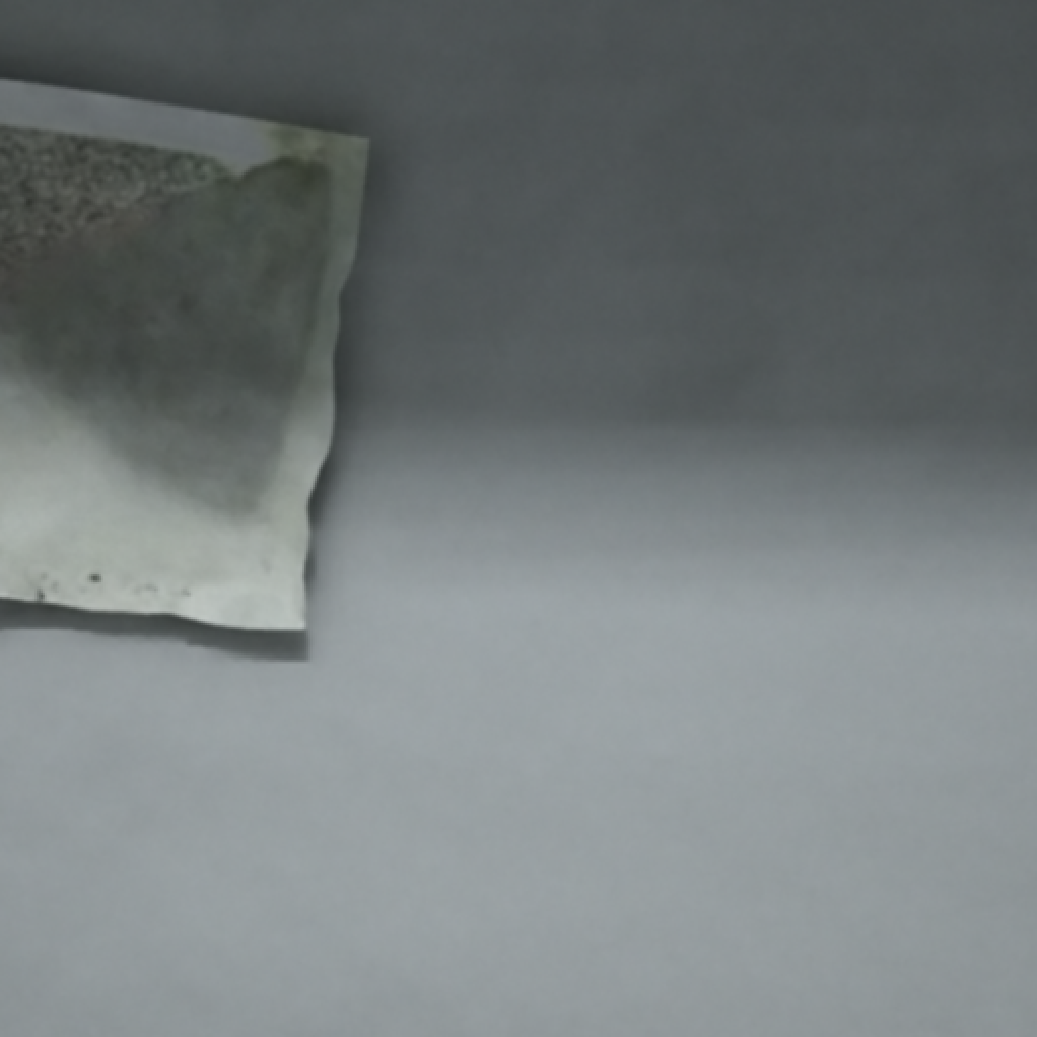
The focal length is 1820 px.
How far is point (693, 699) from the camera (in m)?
0.297
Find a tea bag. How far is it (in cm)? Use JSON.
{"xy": [197, 264], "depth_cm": 27.6}
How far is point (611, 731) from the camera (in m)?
0.298
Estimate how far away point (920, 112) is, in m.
0.273
